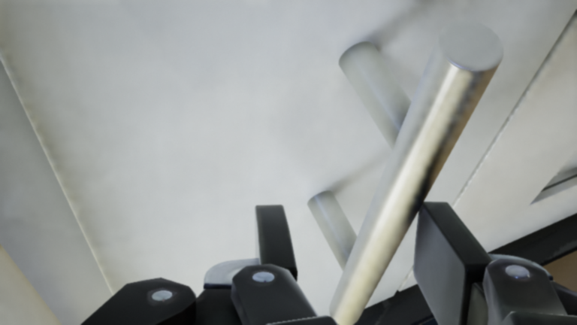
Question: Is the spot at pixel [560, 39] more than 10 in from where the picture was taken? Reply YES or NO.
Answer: NO

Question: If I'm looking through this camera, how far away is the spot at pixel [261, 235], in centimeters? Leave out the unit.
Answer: 14.7

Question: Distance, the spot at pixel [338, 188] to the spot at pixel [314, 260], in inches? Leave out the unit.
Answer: 2.5

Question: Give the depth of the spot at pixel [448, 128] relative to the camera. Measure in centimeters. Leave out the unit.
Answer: 12.8

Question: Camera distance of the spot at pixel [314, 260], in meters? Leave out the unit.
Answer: 0.280

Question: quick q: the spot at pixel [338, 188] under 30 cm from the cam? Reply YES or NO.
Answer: YES

